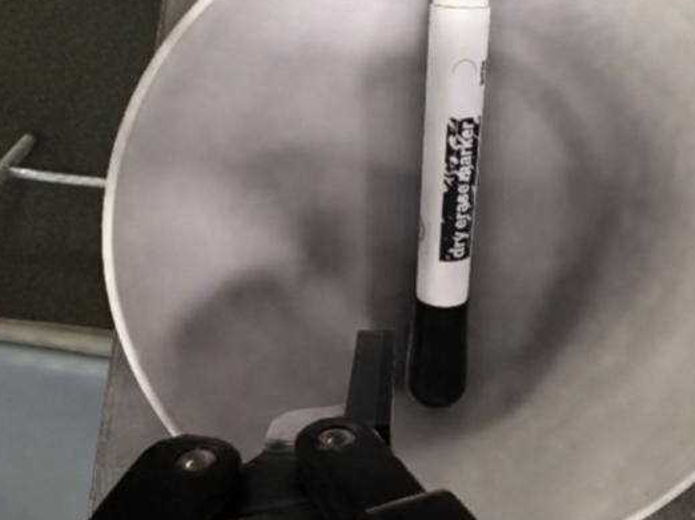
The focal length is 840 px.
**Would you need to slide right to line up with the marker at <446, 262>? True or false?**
False

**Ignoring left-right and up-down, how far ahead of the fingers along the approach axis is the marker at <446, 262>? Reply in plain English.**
Around 7.1cm forward.

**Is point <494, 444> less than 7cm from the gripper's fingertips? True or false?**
False

